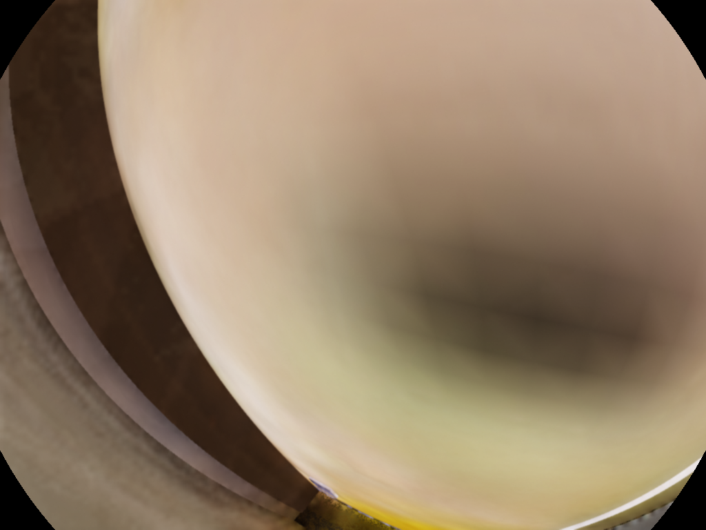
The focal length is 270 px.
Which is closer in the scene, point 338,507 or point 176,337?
point 176,337

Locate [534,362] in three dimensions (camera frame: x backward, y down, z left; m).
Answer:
(-0.080, 0.035, -0.065)

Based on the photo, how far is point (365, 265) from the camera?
0.328 feet

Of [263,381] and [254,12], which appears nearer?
[254,12]

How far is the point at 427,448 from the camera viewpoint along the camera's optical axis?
0.153 meters

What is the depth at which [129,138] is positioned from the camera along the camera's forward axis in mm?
172

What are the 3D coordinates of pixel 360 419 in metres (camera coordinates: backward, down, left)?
(-0.177, 0.111, -0.005)

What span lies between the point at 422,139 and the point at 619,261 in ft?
0.213

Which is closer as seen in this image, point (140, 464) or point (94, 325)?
point (140, 464)

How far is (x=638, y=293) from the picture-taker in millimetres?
48

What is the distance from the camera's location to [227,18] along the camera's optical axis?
7.1 cm

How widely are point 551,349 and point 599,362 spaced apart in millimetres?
21

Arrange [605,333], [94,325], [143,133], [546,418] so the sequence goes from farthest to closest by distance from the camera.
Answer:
1. [94,325]
2. [143,133]
3. [546,418]
4. [605,333]

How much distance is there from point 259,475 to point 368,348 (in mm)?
670

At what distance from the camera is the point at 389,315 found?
0.350ft

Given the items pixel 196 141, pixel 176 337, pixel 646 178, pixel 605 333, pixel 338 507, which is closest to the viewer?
pixel 646 178

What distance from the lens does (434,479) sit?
18.1cm

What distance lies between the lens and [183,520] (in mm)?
129

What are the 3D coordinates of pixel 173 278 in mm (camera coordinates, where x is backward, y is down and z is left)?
(-259, 15, 199)

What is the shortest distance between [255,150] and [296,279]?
6.2 centimetres

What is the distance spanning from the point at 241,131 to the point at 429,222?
84mm

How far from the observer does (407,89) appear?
0.061 metres

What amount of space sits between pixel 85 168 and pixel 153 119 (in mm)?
175
